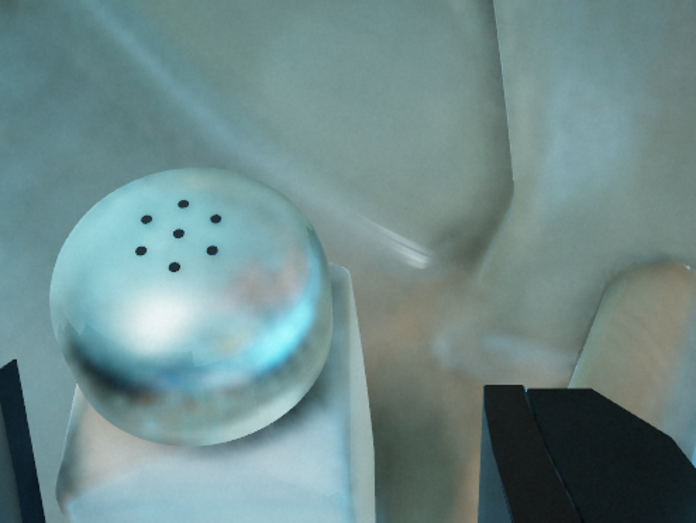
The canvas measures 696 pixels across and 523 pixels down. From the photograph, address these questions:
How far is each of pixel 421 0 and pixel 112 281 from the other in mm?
88

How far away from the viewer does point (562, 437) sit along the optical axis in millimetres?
71

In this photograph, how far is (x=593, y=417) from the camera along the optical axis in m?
0.07

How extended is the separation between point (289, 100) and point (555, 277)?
62 mm

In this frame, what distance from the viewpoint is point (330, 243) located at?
17.8cm

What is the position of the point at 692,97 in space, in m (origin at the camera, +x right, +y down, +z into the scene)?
(0.044, -0.021, 0.114)

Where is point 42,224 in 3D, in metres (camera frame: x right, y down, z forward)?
(-0.054, -0.007, 0.157)

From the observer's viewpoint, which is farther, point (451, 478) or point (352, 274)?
point (352, 274)

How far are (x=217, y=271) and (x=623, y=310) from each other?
0.08m

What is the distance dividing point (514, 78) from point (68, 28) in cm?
9.1

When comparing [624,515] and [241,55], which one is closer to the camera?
[624,515]

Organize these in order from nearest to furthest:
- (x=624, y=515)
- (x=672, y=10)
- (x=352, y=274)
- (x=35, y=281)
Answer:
(x=624, y=515) → (x=672, y=10) → (x=35, y=281) → (x=352, y=274)

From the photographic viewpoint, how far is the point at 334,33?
0.15m

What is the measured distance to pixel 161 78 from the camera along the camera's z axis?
17.7cm

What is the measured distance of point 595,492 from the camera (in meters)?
0.06

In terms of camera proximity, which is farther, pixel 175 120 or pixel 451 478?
pixel 175 120

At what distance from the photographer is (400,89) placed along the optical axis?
15.6 centimetres

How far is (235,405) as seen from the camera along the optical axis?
7.4cm

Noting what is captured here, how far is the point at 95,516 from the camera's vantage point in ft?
0.28

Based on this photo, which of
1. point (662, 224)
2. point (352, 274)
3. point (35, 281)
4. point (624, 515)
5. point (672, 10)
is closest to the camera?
point (624, 515)

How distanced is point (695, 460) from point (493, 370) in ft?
0.16

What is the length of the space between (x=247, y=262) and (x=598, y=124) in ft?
0.23

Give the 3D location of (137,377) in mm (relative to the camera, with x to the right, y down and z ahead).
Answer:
(-17, 9, 71)
